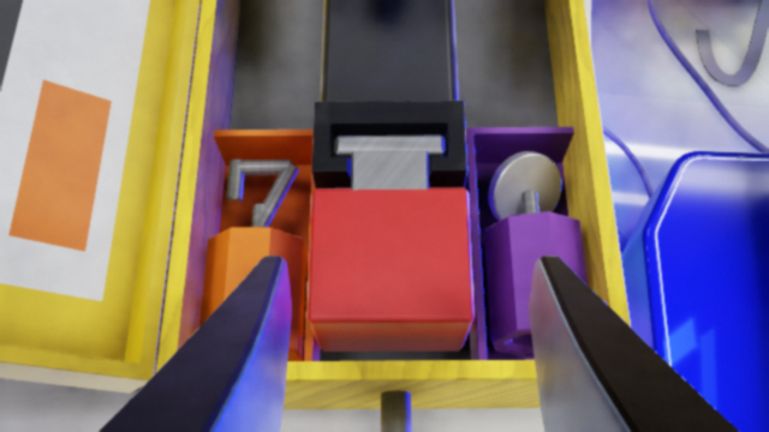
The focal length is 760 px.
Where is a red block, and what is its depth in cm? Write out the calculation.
Position in the image: (407, 298)
Opposite edges: (390, 135), (390, 351)
Size in the image = 351 - 135 = 216 px
Real size ≈ 3.7 cm
Depth = focal length * real size / size in the image = 760 * 3.7 / 216 = 13.0 cm
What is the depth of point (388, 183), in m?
0.126
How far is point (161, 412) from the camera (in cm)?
7.2
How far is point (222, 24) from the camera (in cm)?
15.6
